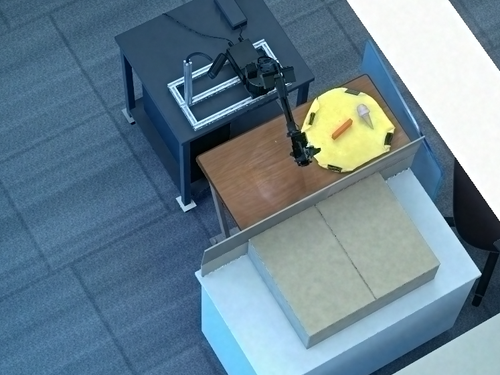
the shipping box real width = 52 centimetres
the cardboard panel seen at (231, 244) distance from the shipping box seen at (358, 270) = 42 centimetres
